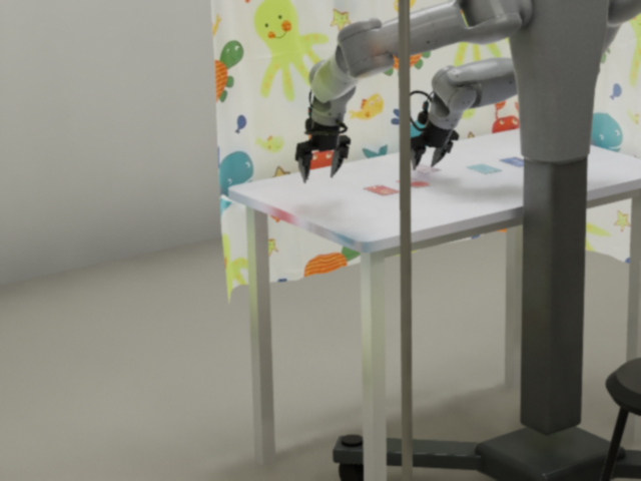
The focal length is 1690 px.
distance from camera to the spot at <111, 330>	17.7 feet
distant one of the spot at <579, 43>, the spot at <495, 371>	The spot at <495, 371>
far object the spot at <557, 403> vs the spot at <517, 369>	The spot at <517, 369>
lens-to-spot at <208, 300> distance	18.6 feet
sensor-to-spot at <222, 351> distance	17.1 feet
